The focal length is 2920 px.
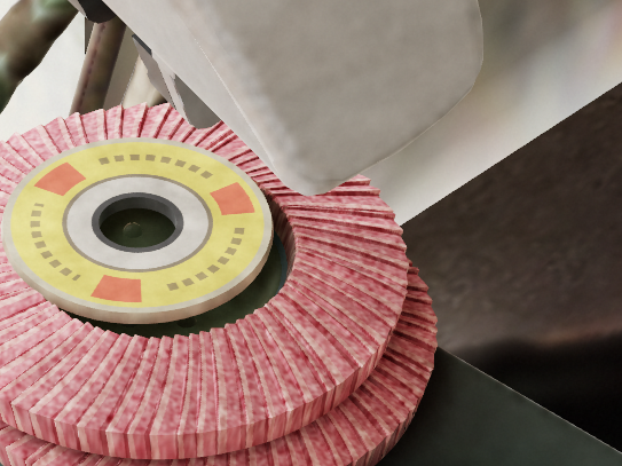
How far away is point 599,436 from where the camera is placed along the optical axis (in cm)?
93.0

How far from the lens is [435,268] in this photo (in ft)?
3.245

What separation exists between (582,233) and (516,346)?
64mm

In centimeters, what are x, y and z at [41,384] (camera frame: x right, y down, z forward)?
(-5.2, 2.9, 57.0)

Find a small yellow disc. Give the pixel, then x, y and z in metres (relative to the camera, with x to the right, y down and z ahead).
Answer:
(49, 214), at (-0.054, -0.004, 0.601)

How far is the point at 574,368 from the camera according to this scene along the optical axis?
0.954m

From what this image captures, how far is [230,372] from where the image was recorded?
22.55 inches

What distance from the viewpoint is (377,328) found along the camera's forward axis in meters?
0.587

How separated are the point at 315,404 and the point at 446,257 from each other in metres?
0.423

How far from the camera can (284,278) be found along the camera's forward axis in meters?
0.600

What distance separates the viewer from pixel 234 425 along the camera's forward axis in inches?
22.23

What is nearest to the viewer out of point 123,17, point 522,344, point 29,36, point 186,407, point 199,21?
point 199,21

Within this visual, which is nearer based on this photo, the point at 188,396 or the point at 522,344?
the point at 188,396

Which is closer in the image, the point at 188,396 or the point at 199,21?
the point at 199,21

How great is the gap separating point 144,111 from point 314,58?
198 millimetres

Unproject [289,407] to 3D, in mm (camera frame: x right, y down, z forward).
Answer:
(-4, 34, 569)

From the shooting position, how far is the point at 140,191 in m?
0.607

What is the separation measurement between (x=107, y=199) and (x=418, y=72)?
162 mm
